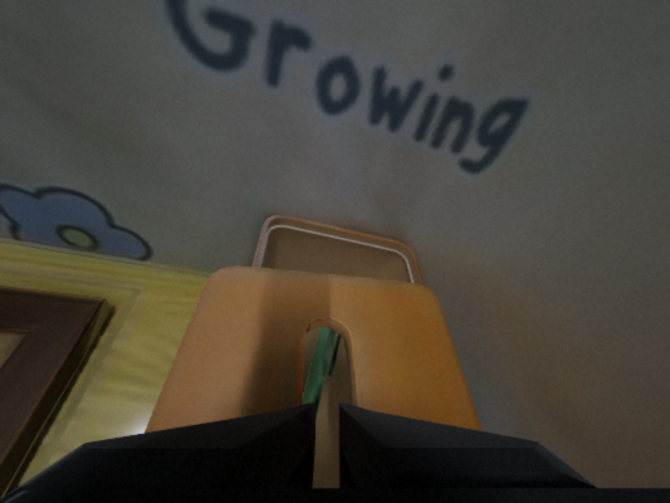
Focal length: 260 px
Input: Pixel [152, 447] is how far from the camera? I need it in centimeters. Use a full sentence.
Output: The distance from the camera to pixel [152, 447] is 2.7 cm.
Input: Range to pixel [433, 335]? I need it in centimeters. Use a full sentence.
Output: The camera is separated from pixel [433, 335] by 12.1 cm.
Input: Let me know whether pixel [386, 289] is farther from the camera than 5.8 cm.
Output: yes
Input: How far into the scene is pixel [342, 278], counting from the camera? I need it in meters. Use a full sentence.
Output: The range from the camera to pixel [342, 278] is 0.132 m.
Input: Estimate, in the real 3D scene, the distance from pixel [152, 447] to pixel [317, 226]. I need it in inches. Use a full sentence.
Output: The actual distance between pixel [152, 447] and pixel [317, 226] is close to 6.7 in.
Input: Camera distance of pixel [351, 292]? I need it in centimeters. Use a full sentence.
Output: Along the camera's viewing axis, pixel [351, 292] is 12.7 cm out.
